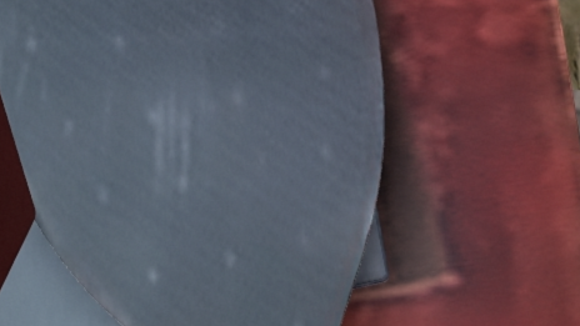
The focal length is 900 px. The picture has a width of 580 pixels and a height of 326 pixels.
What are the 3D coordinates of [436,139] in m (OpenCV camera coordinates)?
(0.047, -0.008, 0.286)

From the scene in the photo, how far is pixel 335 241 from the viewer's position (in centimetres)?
25.9

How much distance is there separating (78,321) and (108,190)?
4.5cm

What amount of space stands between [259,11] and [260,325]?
0.093m

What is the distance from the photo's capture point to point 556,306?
0.895 feet

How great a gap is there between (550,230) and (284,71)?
97 millimetres

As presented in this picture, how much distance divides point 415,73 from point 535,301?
8.2 centimetres

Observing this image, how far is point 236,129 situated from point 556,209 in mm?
103

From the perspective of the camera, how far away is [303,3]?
0.272m

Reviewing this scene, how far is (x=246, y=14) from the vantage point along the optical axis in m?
0.273

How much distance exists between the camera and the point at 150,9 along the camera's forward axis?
0.909 feet

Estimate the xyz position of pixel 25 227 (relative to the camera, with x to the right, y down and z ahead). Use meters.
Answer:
(-0.032, 0.008, 0.117)

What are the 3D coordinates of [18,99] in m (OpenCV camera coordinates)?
(-0.080, -0.019, 0.277)

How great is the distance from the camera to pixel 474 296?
27.6 cm

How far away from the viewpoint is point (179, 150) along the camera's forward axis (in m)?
0.268

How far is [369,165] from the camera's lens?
0.261 m

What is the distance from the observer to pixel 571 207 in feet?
0.909

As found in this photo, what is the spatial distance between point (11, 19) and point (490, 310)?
6.73 inches
